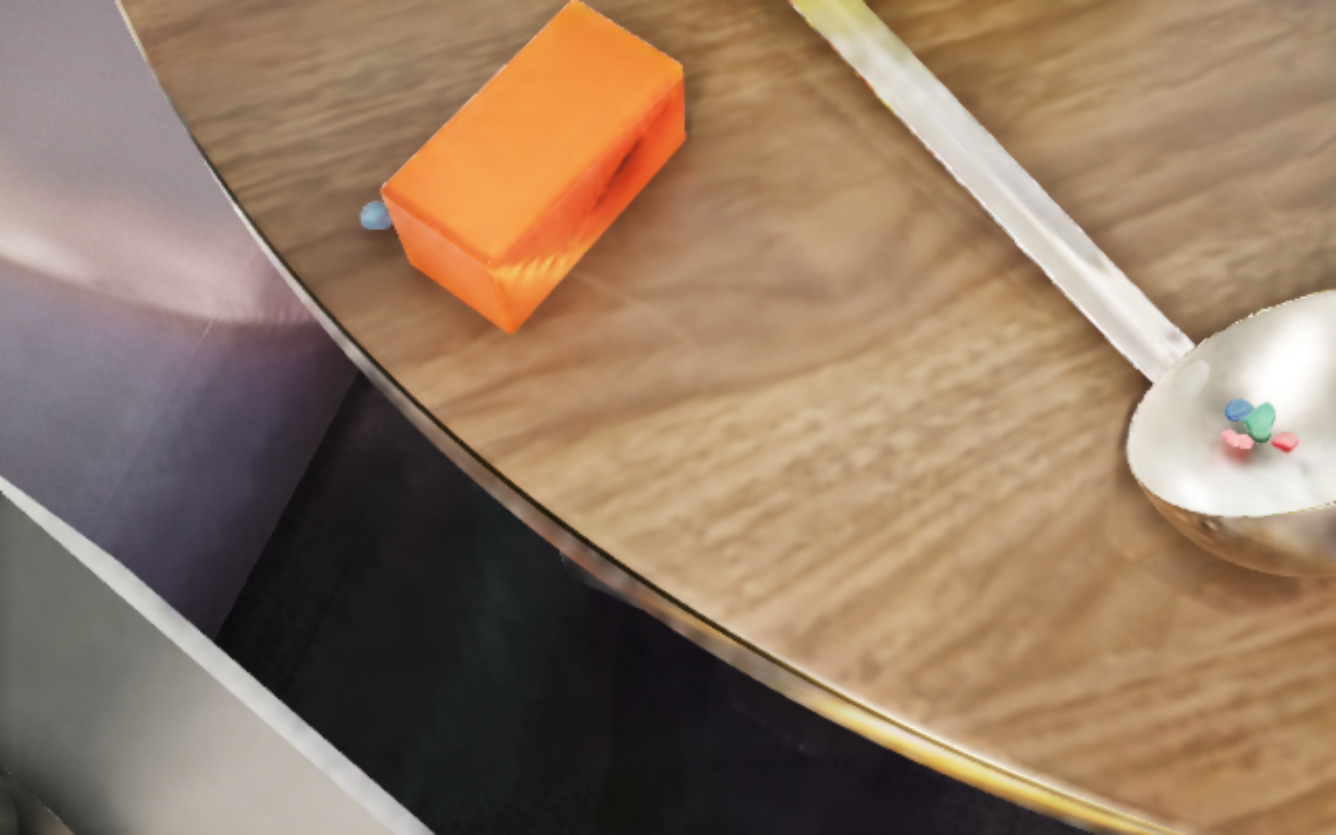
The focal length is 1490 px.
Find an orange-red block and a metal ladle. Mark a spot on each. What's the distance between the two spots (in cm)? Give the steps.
Orange-red block: pixel (554, 153), depth ≈ 29.1 cm
Metal ladle: pixel (1255, 502), depth ≈ 29.0 cm
Offset across the image ≈ 15.2 cm
Depth offset = 29.1 − 29.0 = 0.1 cm
Straight-line distance = √(offset across the image² + depth offset²) = √(15.2² + 0.1²) = 15.2 cm
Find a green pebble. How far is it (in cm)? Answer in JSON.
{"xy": [1261, 433], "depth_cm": 29.2}
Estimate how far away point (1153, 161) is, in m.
0.32
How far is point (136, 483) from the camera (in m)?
1.04
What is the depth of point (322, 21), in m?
0.34
